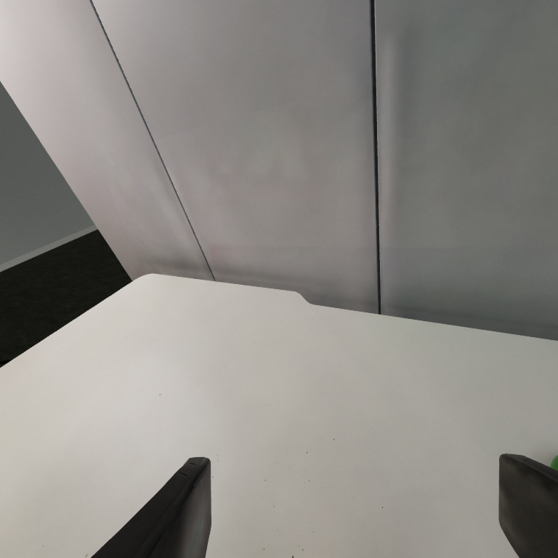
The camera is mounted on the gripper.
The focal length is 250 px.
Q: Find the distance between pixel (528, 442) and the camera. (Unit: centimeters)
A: 22.5 cm.
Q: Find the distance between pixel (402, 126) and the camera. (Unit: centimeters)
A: 28.9 cm.
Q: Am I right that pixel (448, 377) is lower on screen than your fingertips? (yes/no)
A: No.
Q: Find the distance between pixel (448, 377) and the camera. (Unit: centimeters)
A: 28.8 cm.
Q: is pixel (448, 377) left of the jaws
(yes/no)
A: No.
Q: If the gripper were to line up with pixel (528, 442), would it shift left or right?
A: Right.
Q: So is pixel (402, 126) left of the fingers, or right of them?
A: Right.
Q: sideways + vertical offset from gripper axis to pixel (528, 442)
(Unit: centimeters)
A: 19.8 cm right / 9.4 cm down.
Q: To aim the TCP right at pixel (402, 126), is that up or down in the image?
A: Up.
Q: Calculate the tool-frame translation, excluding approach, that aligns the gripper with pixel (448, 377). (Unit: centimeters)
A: 16.6 cm right / 6.3 cm down.
